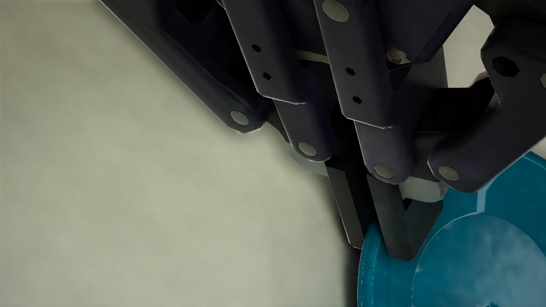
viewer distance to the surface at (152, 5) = 29.3 centimeters
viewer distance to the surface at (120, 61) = 32.8 centimeters
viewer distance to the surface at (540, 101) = 24.8 centimeters
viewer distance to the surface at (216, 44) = 31.6 centimeters
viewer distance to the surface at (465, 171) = 28.0 centimeters
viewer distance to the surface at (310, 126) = 29.8 centimeters
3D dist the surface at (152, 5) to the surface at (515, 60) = 9.2 centimeters
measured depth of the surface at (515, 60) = 24.2 centimeters
